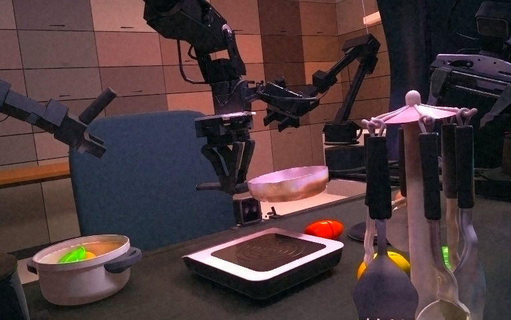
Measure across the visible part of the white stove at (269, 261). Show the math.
Actual size ≈ 16.6 cm
Endpoints: (213, 280), (336, 240)
Apparent size = √((336 − 213)² + (280 − 240)²) = 129 px
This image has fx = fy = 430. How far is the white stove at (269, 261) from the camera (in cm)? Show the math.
Depth = focal length × actual size / apparent size = 430 × 16.6 / 129 = 55.3 cm
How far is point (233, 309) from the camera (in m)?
0.47
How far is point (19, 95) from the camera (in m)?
0.76
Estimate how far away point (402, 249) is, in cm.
37.7
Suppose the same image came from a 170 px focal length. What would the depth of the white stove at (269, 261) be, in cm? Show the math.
Depth = focal length × actual size / apparent size = 170 × 16.6 / 129 = 21.9 cm
